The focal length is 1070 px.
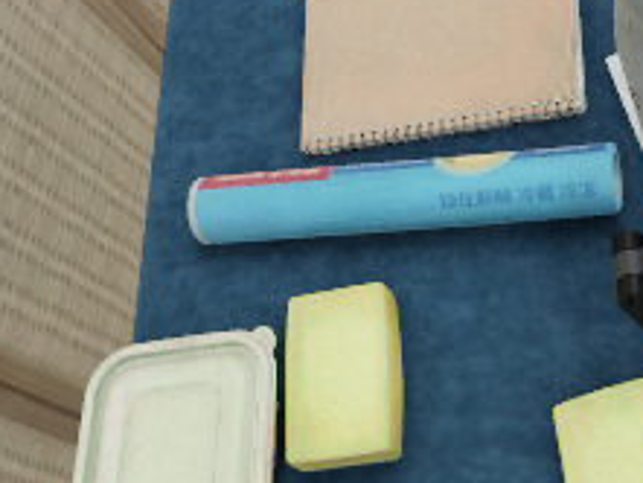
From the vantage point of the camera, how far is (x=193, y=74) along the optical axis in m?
0.880

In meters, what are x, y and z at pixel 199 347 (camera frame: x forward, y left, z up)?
(0.701, 0.072, -0.066)

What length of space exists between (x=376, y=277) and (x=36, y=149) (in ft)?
2.154

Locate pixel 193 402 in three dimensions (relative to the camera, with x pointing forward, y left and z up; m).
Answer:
(0.684, 0.074, -0.098)

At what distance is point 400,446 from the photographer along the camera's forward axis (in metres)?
0.659

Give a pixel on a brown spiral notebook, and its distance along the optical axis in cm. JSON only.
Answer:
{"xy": [472, 74], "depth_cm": 76.3}

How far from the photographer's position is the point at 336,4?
83.9cm

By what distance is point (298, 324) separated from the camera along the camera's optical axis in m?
0.701

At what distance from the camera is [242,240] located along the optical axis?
76.8cm

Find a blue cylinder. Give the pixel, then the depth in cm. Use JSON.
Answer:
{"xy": [600, 193], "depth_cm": 65.2}

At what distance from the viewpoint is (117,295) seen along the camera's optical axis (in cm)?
139.2

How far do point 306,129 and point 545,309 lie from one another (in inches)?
9.21

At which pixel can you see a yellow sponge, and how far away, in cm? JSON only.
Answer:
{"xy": [638, 469], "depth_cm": 57.4}

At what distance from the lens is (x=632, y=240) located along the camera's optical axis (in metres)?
0.353

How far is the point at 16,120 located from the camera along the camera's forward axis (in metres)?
1.253
